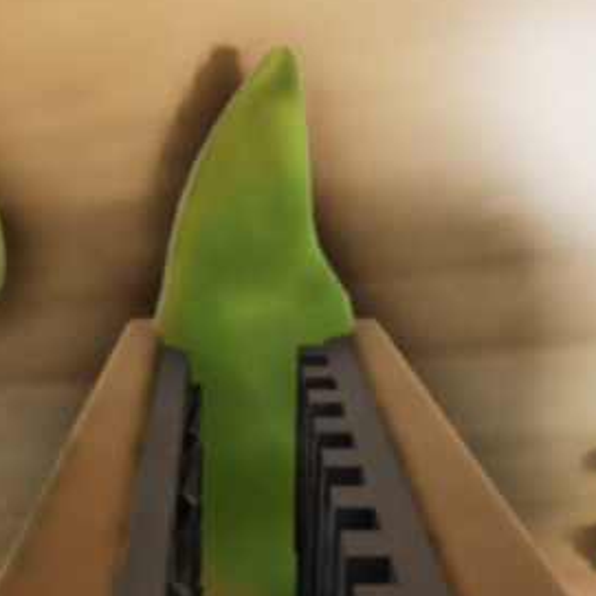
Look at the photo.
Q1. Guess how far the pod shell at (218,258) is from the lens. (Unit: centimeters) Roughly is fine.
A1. 6 cm

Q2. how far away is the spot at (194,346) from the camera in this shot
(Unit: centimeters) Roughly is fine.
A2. 6 cm

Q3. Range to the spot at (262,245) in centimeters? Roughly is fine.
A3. 6 cm

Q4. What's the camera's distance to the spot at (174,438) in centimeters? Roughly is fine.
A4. 5 cm

